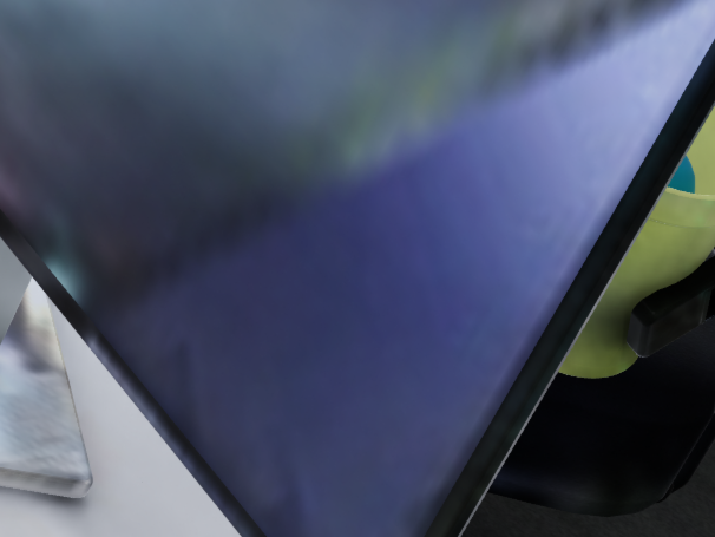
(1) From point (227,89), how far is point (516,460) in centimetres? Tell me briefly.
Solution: I get 104.7 centimeters.
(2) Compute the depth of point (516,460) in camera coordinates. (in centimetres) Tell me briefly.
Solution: Close to 171.0 centimeters.
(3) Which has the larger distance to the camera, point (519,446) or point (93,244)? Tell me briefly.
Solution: Point (519,446), by depth.
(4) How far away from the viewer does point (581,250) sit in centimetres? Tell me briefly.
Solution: Looks like 60.4 centimeters.
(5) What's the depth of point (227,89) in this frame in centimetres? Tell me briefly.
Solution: 68.5 centimeters.
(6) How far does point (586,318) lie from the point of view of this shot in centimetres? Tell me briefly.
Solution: 61.1 centimeters, roughly.
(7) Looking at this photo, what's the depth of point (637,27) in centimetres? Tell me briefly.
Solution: It's roughly 59.4 centimeters from the lens.
